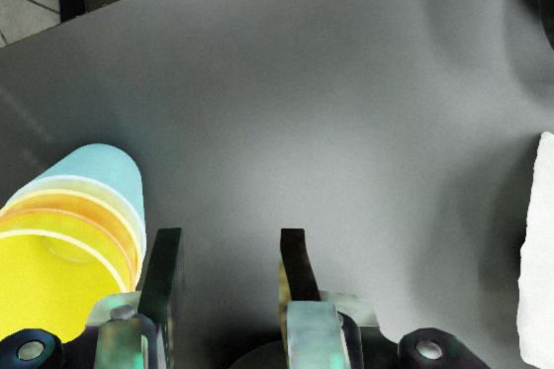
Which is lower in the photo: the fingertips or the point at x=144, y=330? the point at x=144, y=330
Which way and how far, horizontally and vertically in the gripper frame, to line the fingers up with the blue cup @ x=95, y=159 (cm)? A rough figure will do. left: 8 centimeters and down: 3 centimeters
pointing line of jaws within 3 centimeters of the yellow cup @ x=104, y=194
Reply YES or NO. NO
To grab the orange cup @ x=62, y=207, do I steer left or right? left
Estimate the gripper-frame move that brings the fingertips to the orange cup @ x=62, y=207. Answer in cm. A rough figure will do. left: 8 centimeters, down: 2 centimeters and forward: 7 centimeters
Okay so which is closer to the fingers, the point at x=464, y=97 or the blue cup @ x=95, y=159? the blue cup @ x=95, y=159
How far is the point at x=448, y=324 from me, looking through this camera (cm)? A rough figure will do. 42 centimeters
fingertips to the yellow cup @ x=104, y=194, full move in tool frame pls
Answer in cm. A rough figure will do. left: 7 centimeters, down: 3 centimeters and forward: 10 centimeters
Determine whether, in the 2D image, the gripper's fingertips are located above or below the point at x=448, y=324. above
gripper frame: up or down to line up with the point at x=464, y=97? down
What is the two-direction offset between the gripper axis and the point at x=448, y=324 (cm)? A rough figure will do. right: 18 centimeters and down: 20 centimeters
